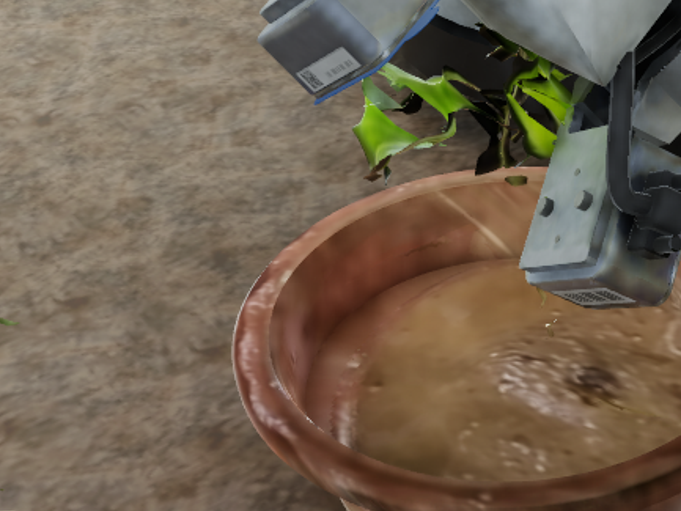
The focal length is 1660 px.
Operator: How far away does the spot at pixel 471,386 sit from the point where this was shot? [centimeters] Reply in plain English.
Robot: It's 66.8 centimeters away.
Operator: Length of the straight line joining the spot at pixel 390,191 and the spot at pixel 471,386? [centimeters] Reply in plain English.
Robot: Close to 10.8 centimeters.
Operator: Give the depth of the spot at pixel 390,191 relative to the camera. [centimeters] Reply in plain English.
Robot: Roughly 73.4 centimeters.
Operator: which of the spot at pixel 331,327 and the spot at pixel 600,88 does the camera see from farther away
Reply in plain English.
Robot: The spot at pixel 331,327, it's more distant.
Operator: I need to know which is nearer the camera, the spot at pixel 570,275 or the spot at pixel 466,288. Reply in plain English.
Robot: I'd say the spot at pixel 570,275.
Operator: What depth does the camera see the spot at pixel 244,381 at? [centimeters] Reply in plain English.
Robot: I'd say 63.7 centimeters.
